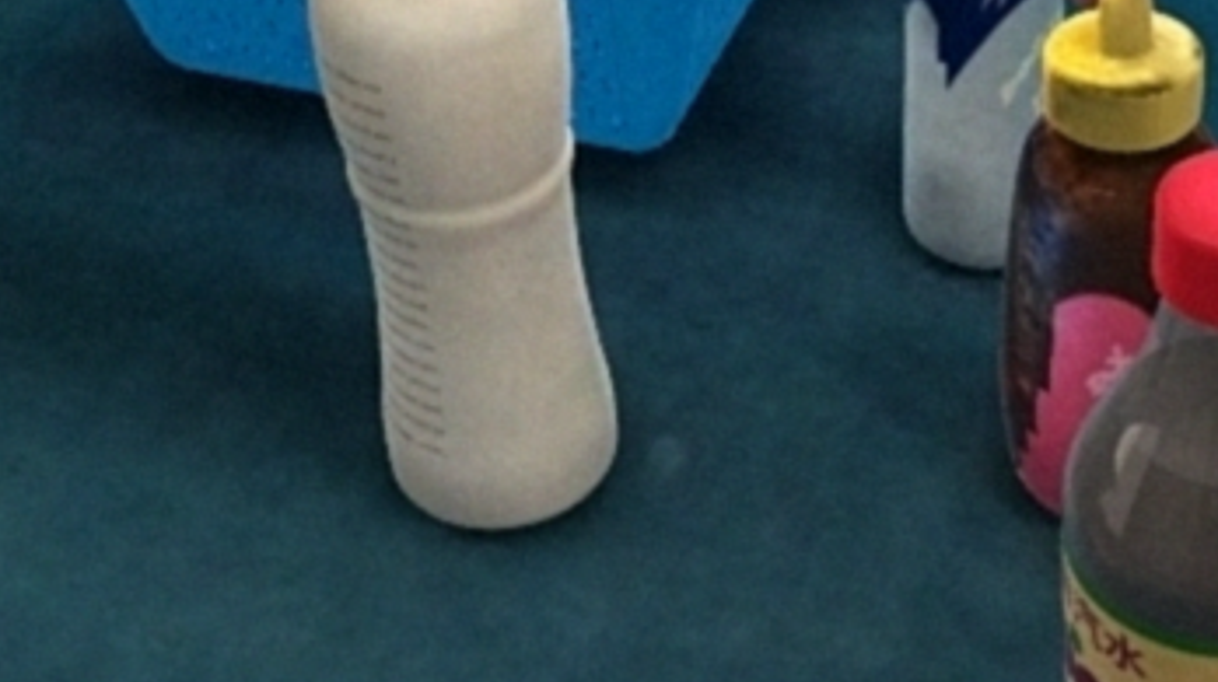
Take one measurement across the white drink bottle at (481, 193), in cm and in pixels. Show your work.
Physical span ~ 5.6 cm
Edge pixels: (360, 208), (570, 183)
Apparent span = sqrt((570 - 360)**2 + (208 - 183)**2) = 211 px
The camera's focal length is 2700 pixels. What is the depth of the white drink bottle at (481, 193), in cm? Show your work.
Distance = focal length * physical span / apparent span = 2700 * 5.6 / 211 = 71.7 cm
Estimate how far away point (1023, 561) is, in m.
0.74
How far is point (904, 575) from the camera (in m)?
0.74
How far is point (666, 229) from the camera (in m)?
0.87
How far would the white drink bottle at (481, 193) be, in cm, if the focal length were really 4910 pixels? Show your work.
Distance = focal length * physical span / apparent span = 4910 * 5.6 / 211 = 130.3 cm
